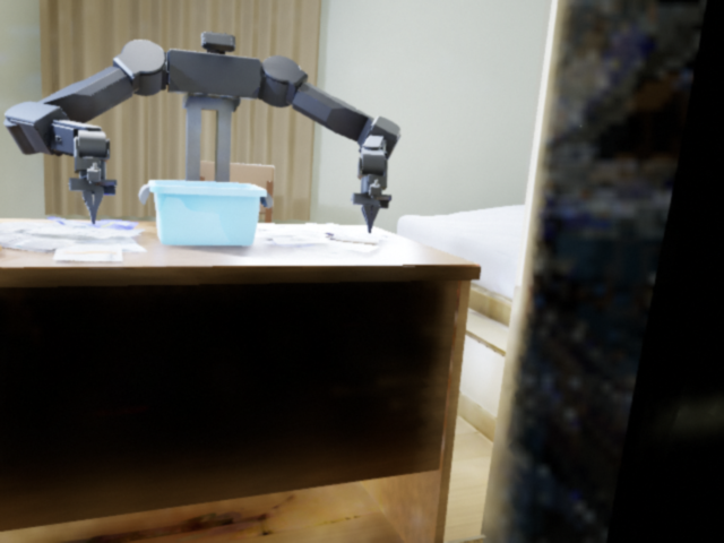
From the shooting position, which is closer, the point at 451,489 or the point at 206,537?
the point at 206,537

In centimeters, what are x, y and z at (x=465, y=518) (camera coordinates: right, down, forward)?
(29.5, 70.4, 181.8)

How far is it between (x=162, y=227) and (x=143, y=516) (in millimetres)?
857

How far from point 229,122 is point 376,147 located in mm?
591

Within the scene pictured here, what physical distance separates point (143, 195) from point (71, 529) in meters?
0.92

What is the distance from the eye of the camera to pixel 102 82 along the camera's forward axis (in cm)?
173.5

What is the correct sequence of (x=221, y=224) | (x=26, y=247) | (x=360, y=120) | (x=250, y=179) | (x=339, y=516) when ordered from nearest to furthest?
(x=26, y=247)
(x=221, y=224)
(x=339, y=516)
(x=360, y=120)
(x=250, y=179)

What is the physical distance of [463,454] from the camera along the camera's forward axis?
2.21m

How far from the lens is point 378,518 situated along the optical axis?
1788mm

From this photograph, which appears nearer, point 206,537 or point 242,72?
point 206,537

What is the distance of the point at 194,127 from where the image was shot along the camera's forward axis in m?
2.00

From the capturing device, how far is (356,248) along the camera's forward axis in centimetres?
146.0

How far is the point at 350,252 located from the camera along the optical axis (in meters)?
1.43

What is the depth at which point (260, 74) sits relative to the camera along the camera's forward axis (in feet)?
6.32

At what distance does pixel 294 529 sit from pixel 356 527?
0.555ft

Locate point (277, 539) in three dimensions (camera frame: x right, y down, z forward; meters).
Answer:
(-0.220, 0.698, 1.665)

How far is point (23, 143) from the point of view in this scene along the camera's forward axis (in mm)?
1635

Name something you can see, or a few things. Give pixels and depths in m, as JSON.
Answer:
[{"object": "blue box", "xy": [221, 212], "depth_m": 1.378}, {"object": "silver packet", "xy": [88, 233], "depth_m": 1.292}]
